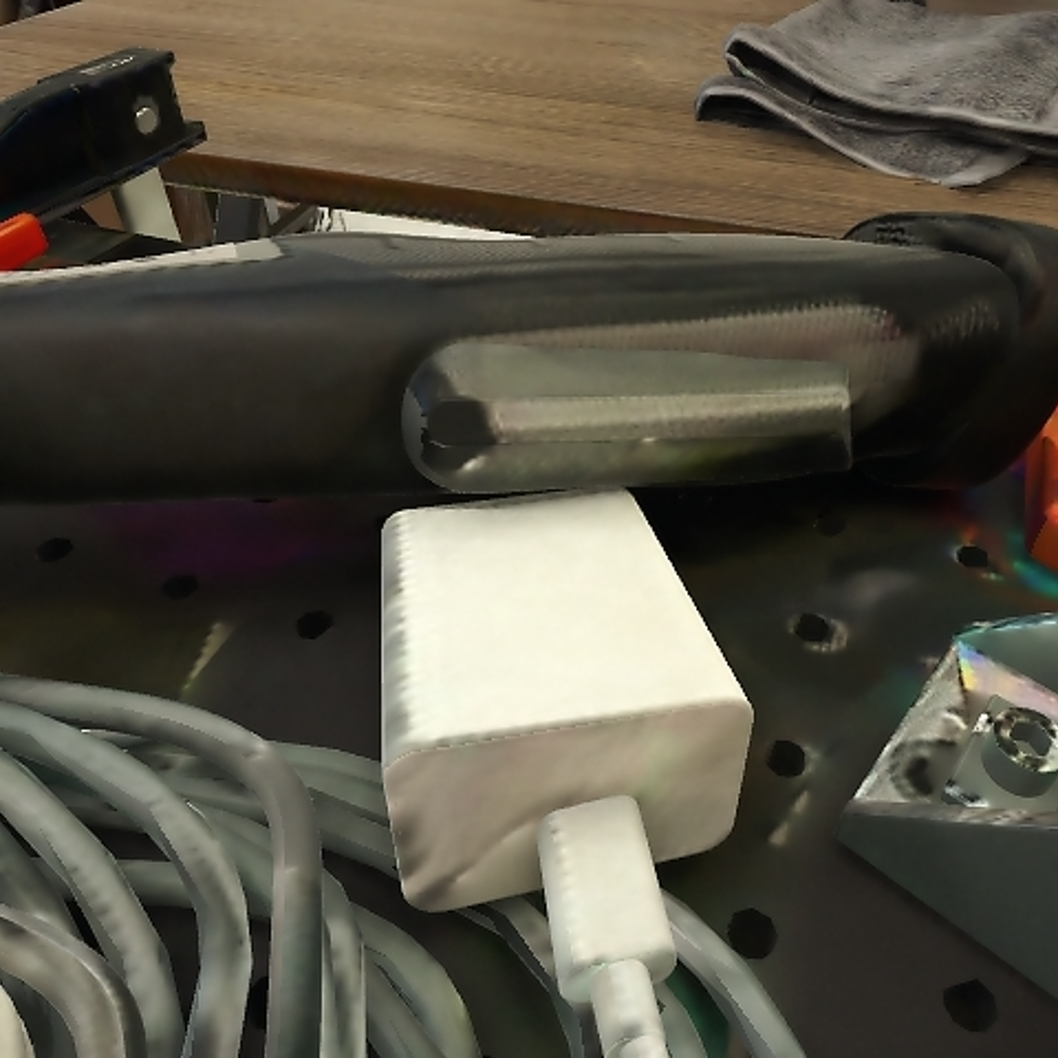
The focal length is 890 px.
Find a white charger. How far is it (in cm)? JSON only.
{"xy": [477, 679], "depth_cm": 9.3}
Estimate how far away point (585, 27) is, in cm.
48.8
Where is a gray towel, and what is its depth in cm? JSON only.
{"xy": [924, 106], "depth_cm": 33.6}
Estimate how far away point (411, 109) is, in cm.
38.1
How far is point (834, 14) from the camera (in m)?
0.421
